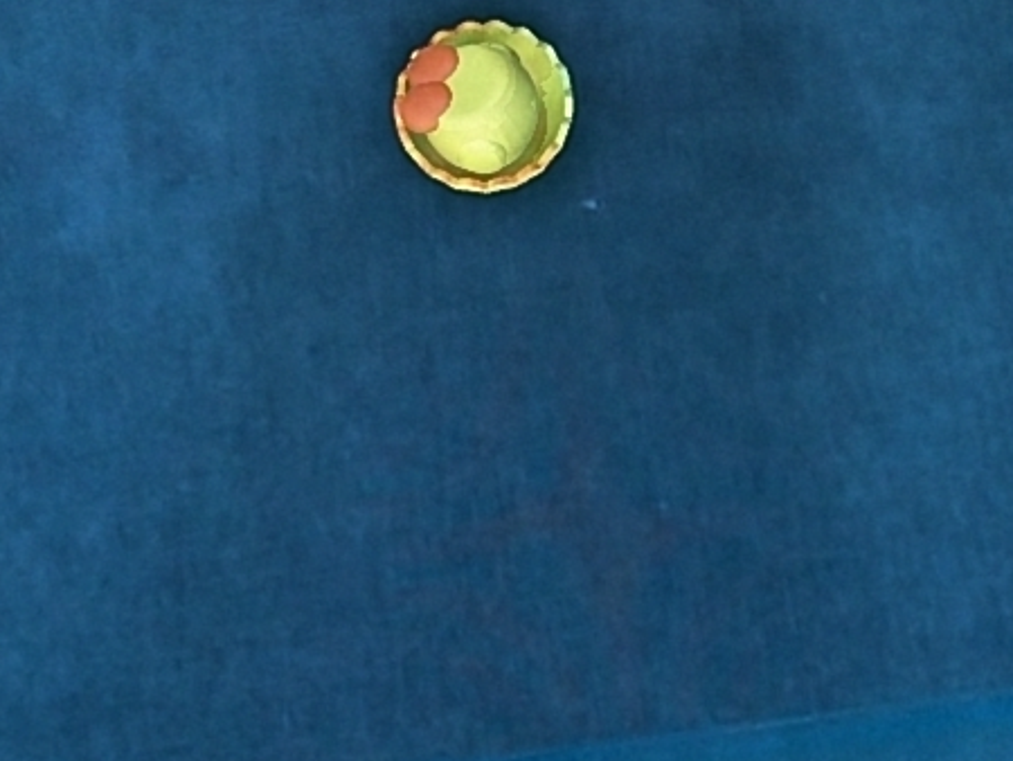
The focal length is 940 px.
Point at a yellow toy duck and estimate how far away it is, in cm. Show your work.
Location: (453, 111)
Edges: (407, 91), (537, 117)
Size in pixels = √((537 − 407)² + (117 − 91)²) = 133 px
Actual size ≈ 3.3 cm
Distance = focal length × actual size / size in pixels = 940 × 3.3 / 133 = 23.3 cm
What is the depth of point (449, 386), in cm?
24.1
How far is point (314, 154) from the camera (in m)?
0.257
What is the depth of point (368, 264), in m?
0.249
